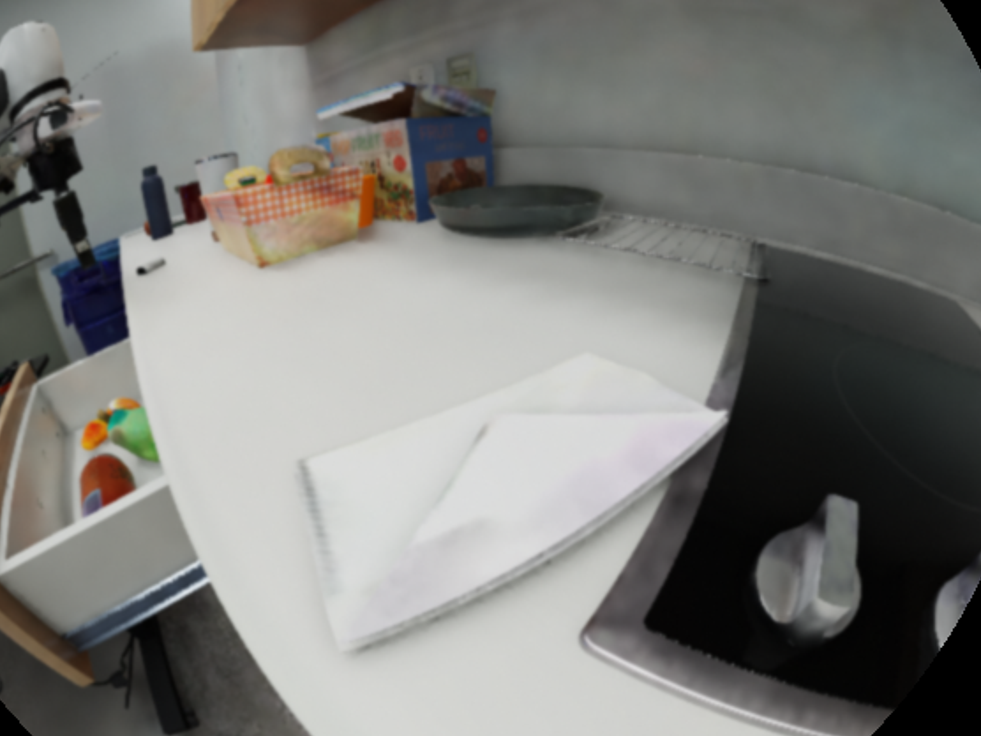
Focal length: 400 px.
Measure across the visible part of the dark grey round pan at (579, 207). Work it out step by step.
Real span ~ 20.7 cm
Edge pixels: (434, 211), (599, 211)
Apparent span = 599 - 434 = 165 px
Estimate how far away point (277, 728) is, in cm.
50.9
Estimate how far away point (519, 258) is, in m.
0.389
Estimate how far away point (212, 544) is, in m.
0.115
